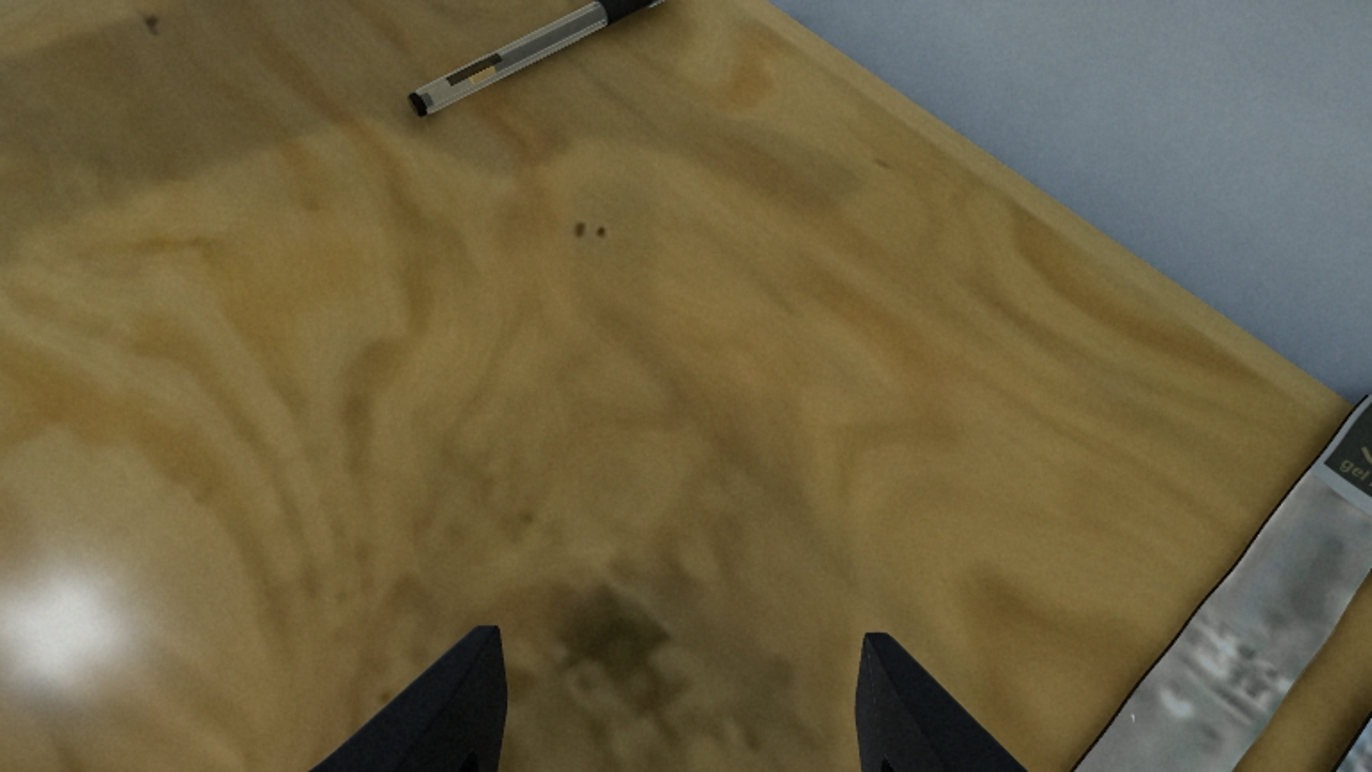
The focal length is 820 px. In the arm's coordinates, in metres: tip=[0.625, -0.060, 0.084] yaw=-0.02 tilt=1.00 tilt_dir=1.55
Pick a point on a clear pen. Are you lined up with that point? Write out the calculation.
Clear pen: pixel (576, 29)
Where the gripper would land if it went straight down: (683, 755)
Offset right in the image ~ -0.047 m
Offset up in the image ~ 0.257 m
Image right, in the arm's axes = (cos(yaw), sin(yaw)) = (cos(-0.02), sin(-0.02)) = (1.000, -0.020)
Image up, in the arm's axes = (-sin(yaw), cos(yaw)) = (0.020, 1.000)
Move = offset right * image right + offset up * image up = -0.047 * (1.000, -0.020) + 0.257 * (0.020, 1.000) = (-0.042, 0.258) m
New position = tip + move = (0.625, -0.060) + (-0.042, 0.258) = (0.583, 0.198) m
Distance to move = sqrt((-0.042)**2 + 0.258**2) = 0.261 m
Lined up (within 0.02 m)? 0.261 >= 0.02, so no
